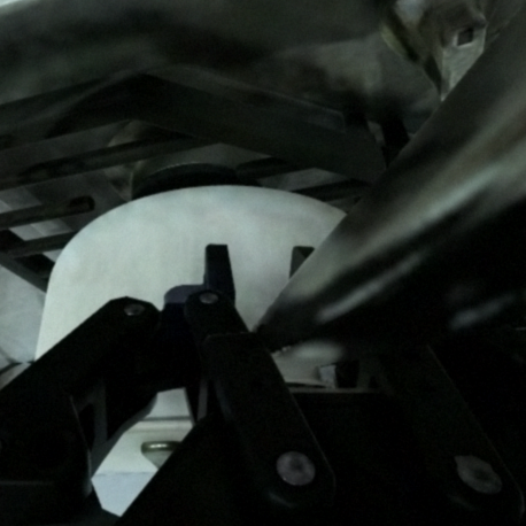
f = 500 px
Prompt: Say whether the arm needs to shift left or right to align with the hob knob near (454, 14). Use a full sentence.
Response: Relative to my fingers, the hob knob near (454, 14) is on my right.

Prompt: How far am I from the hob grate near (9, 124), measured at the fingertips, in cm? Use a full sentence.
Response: The separation between the fingertips and the hob grate near (9, 124) measures 12.6 cm.

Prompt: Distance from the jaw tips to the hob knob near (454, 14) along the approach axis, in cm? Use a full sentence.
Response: Along the tool axis, the hob knob near (454, 14) sits beyond the tool tip by 2.2 cm.

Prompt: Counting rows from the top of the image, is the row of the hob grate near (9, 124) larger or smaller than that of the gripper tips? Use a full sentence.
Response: The row number is smaller for the hob grate near (9, 124).

